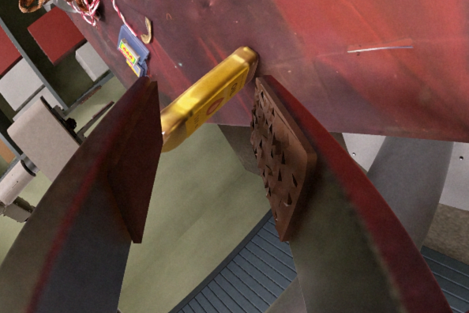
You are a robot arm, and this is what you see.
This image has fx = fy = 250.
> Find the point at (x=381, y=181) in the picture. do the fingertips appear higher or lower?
Higher
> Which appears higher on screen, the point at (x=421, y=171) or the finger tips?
The finger tips
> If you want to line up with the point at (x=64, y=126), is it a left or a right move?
Left
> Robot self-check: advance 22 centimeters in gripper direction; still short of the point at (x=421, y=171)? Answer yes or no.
No
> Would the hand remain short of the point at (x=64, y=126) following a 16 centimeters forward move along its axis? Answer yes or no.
Yes
